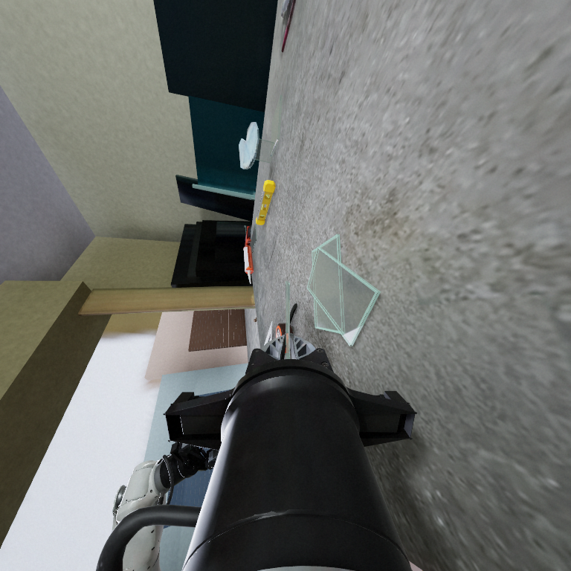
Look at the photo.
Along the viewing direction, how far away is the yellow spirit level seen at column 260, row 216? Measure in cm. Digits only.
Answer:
77.8
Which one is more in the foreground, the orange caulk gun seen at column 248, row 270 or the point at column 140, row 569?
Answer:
point at column 140, row 569
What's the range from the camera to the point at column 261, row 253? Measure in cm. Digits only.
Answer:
89.3
